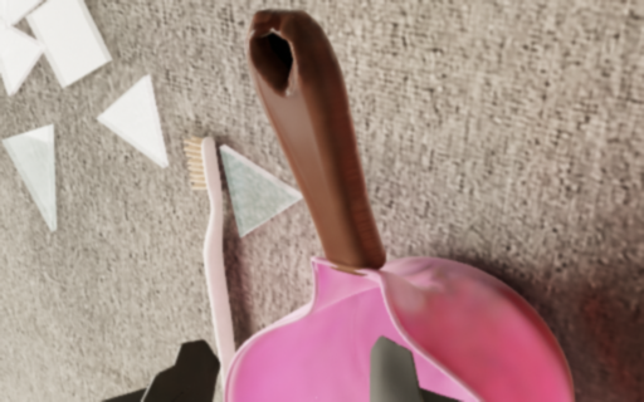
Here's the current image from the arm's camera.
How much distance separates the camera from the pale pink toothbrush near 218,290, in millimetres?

477 millimetres

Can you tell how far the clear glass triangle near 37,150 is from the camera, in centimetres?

52.9 centimetres

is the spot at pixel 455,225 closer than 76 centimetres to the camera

yes

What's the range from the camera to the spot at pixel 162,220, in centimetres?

49.6 centimetres

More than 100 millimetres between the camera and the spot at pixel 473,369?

yes

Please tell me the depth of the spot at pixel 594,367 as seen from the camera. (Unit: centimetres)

37.0 centimetres

